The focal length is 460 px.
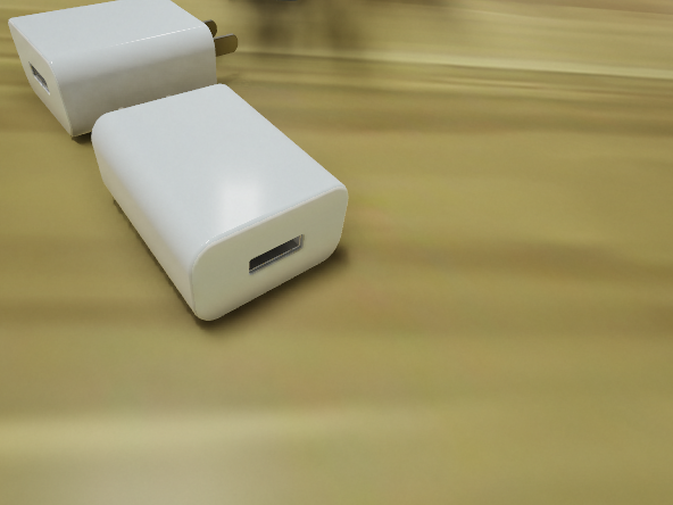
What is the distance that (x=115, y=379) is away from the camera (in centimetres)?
8.1

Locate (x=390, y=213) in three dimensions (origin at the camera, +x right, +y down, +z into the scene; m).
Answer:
(0.014, -0.010, 0.121)

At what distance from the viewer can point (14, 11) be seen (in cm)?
17.1

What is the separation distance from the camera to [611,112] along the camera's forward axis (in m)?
0.175

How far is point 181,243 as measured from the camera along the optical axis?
0.078m

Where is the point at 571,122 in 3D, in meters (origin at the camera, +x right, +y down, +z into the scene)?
(0.082, -0.046, 0.166)

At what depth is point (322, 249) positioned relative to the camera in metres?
0.102

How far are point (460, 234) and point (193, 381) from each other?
7.3 centimetres

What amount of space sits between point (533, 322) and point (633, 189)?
0.227ft

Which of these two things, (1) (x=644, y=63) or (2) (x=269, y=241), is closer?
(2) (x=269, y=241)

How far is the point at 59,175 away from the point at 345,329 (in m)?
0.082

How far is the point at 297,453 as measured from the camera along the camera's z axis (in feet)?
0.255

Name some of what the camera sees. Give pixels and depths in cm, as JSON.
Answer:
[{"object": "white plug", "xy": [167, 175], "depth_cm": 8.5}]

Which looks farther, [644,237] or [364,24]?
[364,24]

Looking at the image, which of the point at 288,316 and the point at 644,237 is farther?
the point at 644,237

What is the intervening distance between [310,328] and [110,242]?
0.161ft

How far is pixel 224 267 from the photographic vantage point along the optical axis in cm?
8.2

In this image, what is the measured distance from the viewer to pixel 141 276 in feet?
0.316
